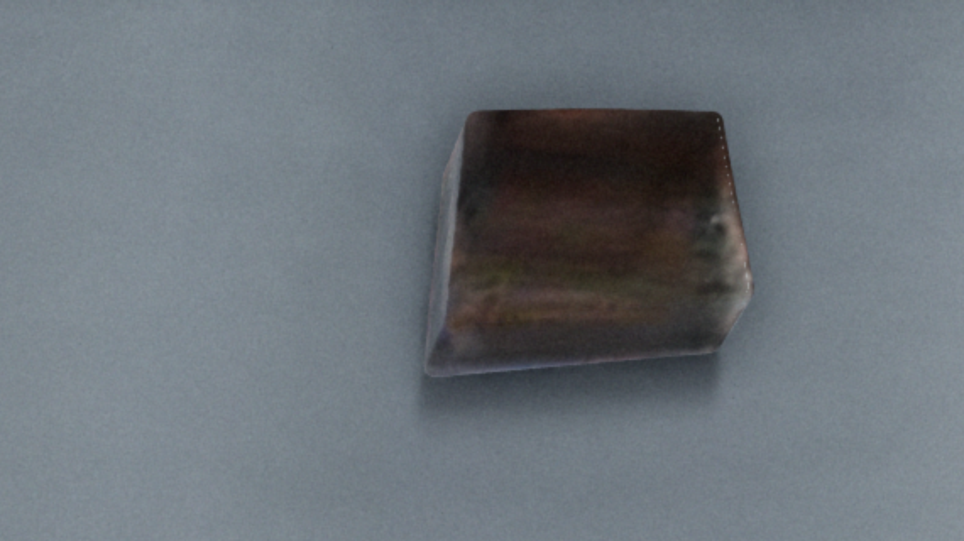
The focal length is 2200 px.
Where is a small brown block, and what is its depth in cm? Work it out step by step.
Location: (580, 207)
Endpoints: (436, 244), (743, 235)
Apparent size = sqrt((743 - 436)^2 + (244 - 235)^2) = 307 px
Actual size: about 5.2 cm
Distance = focal length * actual size / apparent size = 2200 * 5.2 / 307 = 37.3 cm
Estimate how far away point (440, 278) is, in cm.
37.4
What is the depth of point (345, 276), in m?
0.384
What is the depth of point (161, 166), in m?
0.399
